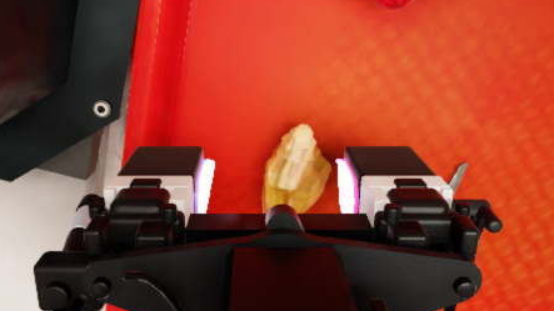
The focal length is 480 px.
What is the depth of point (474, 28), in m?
0.212
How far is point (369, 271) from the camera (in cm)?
12.3
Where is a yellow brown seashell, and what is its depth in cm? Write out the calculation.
Pixel: (309, 171)
Edges: (265, 168), (331, 168)
Span in the image = 331 - 265 = 66 px
Real span ≈ 3.0 cm
Distance from the camera = focal length × real span / span in the image = 480 × 3.0 / 66 = 21.8 cm
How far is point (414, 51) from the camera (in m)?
0.216
